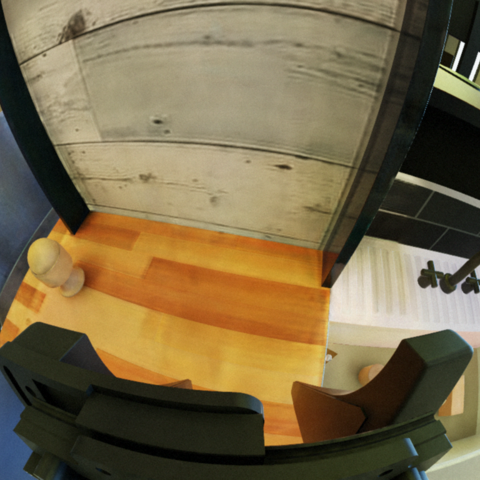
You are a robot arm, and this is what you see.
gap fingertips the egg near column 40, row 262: 21.6 centimetres
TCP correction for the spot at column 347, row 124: 7.4 centimetres to the right, 16.5 centimetres up
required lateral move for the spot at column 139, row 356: left
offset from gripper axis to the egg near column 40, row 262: 19.9 centimetres to the left, 5.8 centimetres up
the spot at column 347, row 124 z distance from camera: 14.6 centimetres
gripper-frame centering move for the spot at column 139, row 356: 10.0 centimetres to the left, 3.4 centimetres down
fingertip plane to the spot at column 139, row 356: 5.7 centimetres
